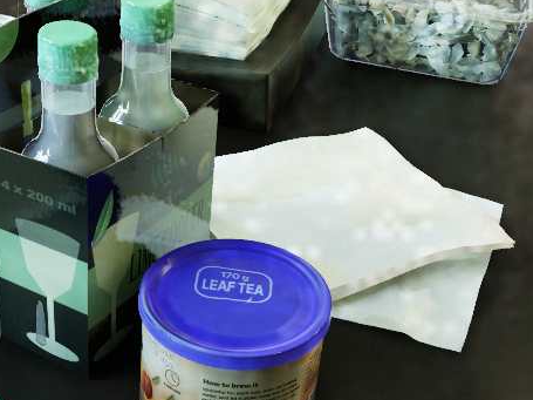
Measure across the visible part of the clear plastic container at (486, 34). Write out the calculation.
True size ≈ 16.3 cm
Edges: (326, 19), (528, 24)
Apparent size = √((528 − 326)² + (24 − 19)²) = 202 px
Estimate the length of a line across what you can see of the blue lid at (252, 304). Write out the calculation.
True size ≈ 8.6 cm
Edges: (138, 296), (331, 311)
Apparent size = √((331 − 138)² + (311 − 296)²) = 194 px
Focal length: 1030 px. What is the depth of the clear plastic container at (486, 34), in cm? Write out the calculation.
Depth = focal length × true size ÷ apparent size = 1030 × 16.3 ÷ 202 = 83.1 cm
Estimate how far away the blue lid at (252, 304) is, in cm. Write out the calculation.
Depth = focal length × true size ÷ apparent size = 1030 × 8.6 ÷ 194 = 45.7 cm
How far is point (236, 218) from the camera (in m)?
0.61
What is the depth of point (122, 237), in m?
0.48
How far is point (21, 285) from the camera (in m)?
0.49
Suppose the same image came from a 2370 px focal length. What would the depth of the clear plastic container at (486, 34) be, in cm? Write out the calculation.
Depth = focal length × true size ÷ apparent size = 2370 × 16.3 ÷ 202 = 191.2 cm
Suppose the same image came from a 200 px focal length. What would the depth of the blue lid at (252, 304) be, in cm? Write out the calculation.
Depth = focal length × true size ÷ apparent size = 200 × 8.6 ÷ 194 = 8.9 cm
